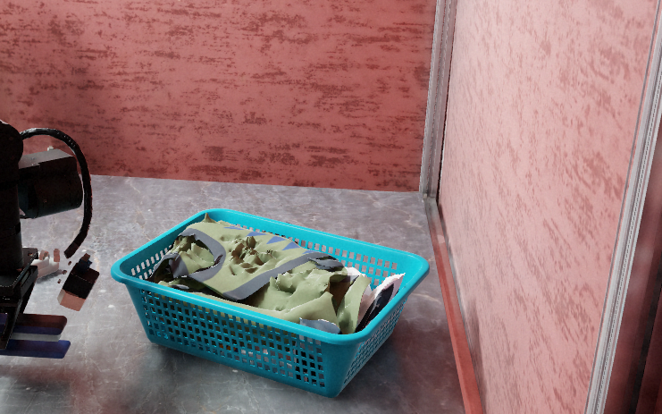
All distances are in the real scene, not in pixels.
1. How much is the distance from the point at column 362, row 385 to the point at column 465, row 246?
That's roughly 0.3 m.
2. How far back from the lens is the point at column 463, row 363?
Around 1.3 m.
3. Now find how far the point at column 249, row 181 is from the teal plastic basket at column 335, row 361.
I get 0.8 m.
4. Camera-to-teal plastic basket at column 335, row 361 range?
1.1 m or so.
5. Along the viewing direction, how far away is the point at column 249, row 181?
1.9 m from the camera.
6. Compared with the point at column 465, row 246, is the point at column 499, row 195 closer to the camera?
yes
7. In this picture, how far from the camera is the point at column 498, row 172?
The camera is 1.1 m from the point at column 498, row 172.
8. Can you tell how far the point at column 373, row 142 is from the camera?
It's roughly 1.8 m from the lens.
